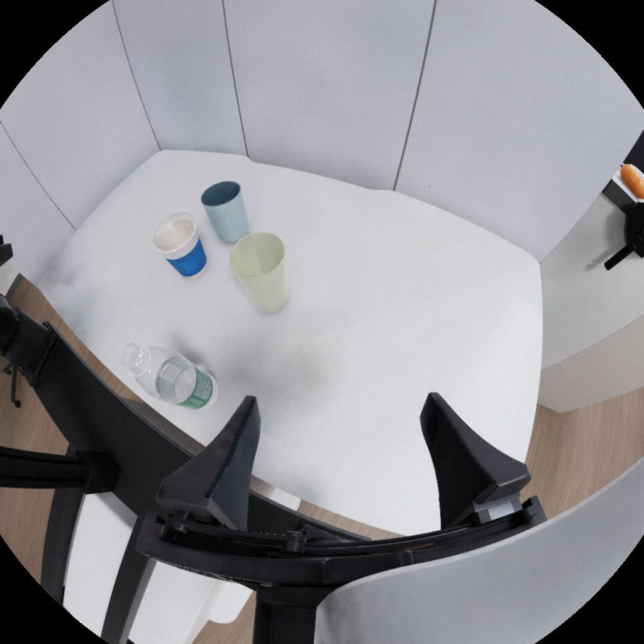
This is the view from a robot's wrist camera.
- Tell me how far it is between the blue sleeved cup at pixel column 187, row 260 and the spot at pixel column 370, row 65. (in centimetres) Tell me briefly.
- About 47.0 cm.
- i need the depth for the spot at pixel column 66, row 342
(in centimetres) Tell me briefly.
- I'd estimate 34.5 cm.
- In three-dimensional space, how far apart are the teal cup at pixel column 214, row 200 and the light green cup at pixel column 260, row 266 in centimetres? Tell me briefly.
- Straight line: 17.8 cm.
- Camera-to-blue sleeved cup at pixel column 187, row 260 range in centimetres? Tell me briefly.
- The depth is 38.5 cm.
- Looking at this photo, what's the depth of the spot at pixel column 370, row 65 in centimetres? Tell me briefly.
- 30.6 cm.
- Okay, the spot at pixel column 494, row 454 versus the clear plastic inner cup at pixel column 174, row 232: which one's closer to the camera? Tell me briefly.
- The spot at pixel column 494, row 454 is closer.
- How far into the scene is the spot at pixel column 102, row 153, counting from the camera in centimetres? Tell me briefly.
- I'd say 48.2 cm.
